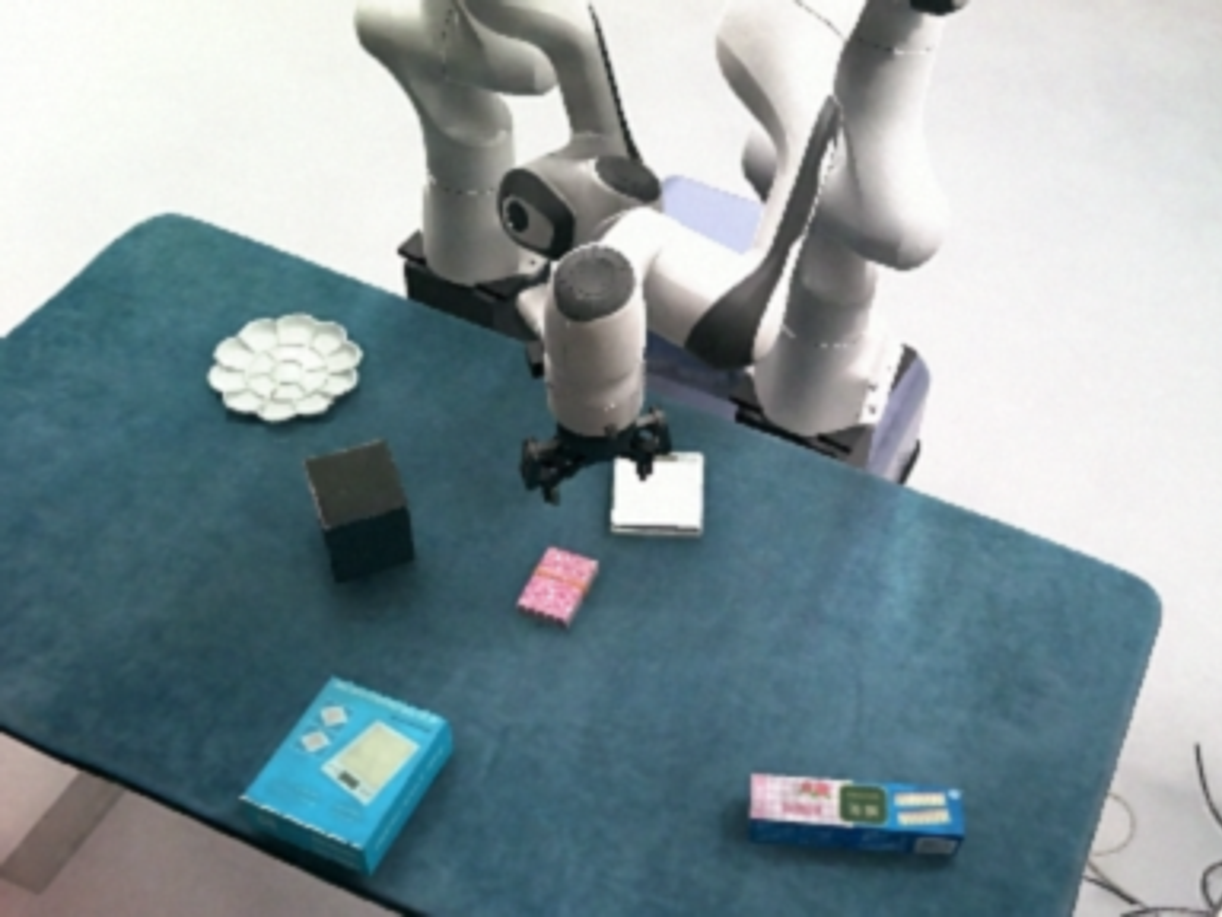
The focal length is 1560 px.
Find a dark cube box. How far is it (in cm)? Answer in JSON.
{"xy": [358, 539], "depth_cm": 167.5}
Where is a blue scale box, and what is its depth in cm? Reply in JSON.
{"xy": [319, 797], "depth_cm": 148.2}
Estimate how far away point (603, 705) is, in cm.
164.9
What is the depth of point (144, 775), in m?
1.542
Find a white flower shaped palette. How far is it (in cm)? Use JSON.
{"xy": [307, 377], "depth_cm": 190.9}
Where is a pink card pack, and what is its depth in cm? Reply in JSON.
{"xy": [571, 577], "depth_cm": 173.1}
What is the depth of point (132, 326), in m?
1.935
